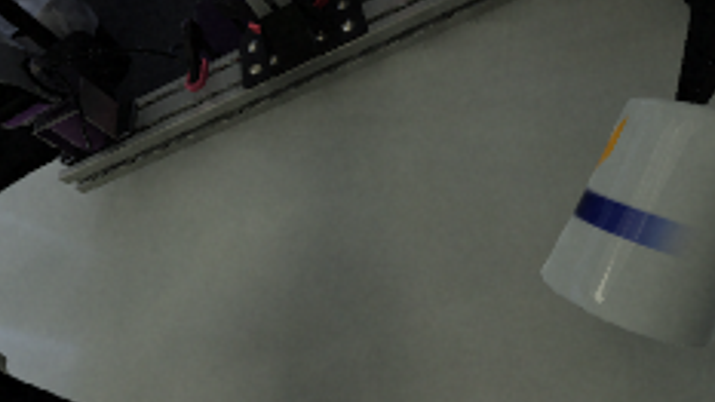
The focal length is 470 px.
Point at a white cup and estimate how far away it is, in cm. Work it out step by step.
Pixel: (667, 164)
Edges: (619, 325), (704, 104)
Size in the image = √((704 − 619)² + (325 − 104)²) = 237 px
Real size ≈ 9.8 cm
Depth = focal length × real size ÷ size in the image = 470 × 9.8 ÷ 237 = 19.4 cm
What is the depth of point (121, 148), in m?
0.583
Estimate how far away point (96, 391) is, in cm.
48.2
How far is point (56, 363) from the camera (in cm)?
51.9
